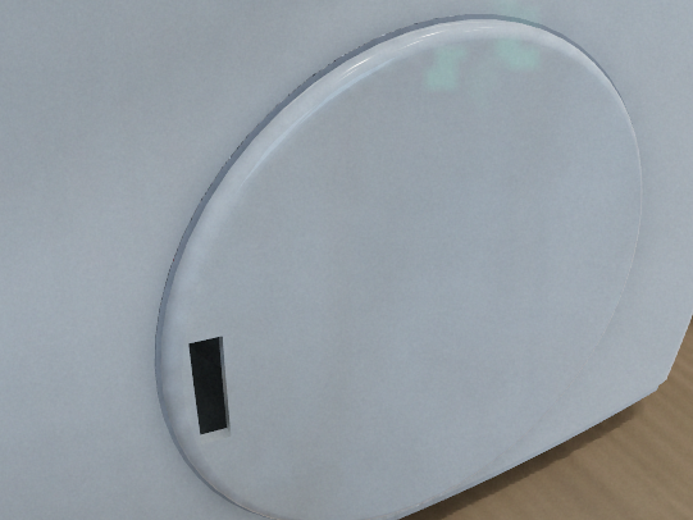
### please estimate depth for the washing machine filter cover at 502,252
Use cm.
10.6cm.

### Is the spot at pixel 557,364 farther from the camera than the spot at pixel 159,19, or is it the other way around?
The spot at pixel 557,364.

### For this image, determine the depth of the spot at pixel 324,181. Use cm.
8.2cm.

### hey which is further back, the spot at pixel 689,87 or the spot at pixel 387,196
The spot at pixel 689,87.

### what is distance of the spot at pixel 393,482 to the camera
Use cm.
12.5cm.

### depth of the spot at pixel 74,56
Use cm.
6.1cm.

### How long would a straight line from the spot at pixel 689,87 to the washing machine filter cover at 502,252 be? Use cm.
6.5cm.

